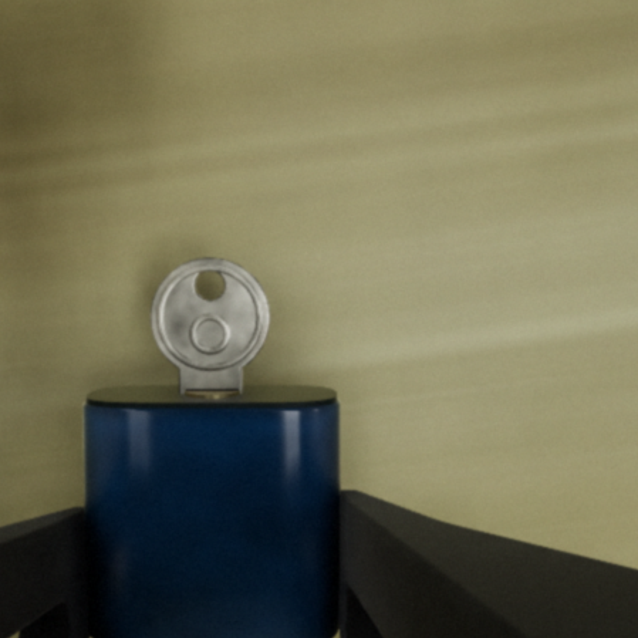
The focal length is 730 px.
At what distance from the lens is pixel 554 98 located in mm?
144

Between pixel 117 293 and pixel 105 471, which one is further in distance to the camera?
pixel 117 293

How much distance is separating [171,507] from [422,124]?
88 millimetres

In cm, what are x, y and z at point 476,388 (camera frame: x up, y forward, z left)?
(-1.4, 15.0, -3.2)

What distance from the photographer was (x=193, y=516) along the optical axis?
92mm

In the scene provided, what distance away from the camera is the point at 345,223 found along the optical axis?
14.3cm

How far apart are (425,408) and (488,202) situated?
4.3 centimetres

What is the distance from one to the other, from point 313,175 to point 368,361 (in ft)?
0.126

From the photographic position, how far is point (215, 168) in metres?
0.139

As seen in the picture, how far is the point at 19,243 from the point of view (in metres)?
0.137

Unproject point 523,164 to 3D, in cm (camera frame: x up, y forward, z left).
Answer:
(3.0, 14.5, -4.0)

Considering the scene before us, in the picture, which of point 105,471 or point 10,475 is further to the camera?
point 10,475

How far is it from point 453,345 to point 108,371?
0.069m

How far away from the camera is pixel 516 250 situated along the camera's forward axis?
0.147 meters

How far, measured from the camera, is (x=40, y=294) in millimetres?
139

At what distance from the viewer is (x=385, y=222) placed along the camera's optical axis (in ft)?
0.471

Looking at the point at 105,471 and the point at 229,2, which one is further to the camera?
the point at 229,2

